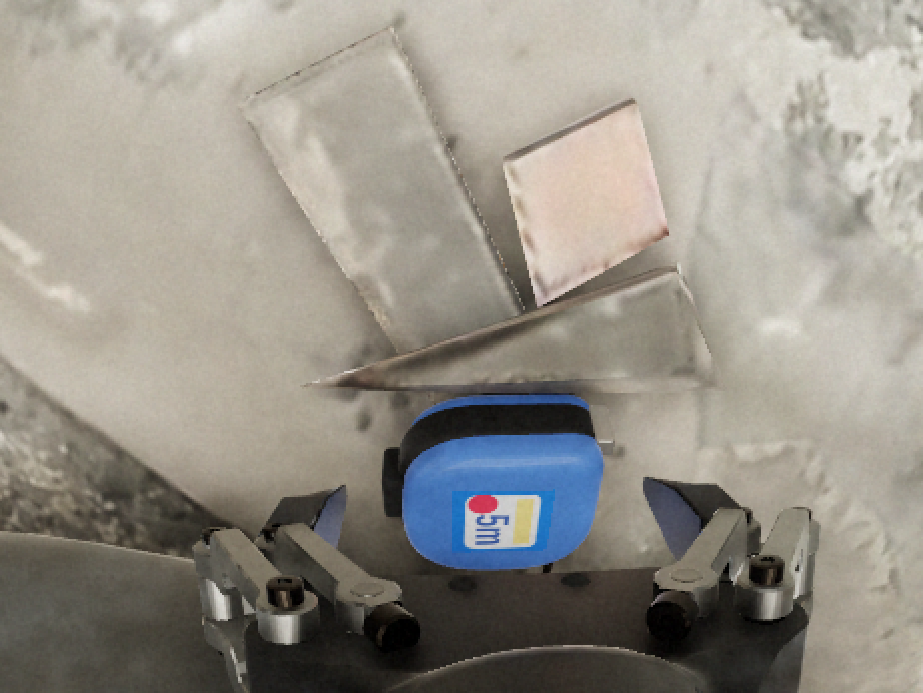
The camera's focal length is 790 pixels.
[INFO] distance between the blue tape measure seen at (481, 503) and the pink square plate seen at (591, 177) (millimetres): 102
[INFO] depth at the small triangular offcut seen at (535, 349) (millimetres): 228
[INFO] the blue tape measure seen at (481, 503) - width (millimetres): 65
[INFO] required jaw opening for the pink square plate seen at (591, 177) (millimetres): 44
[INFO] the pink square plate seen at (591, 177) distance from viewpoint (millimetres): 230
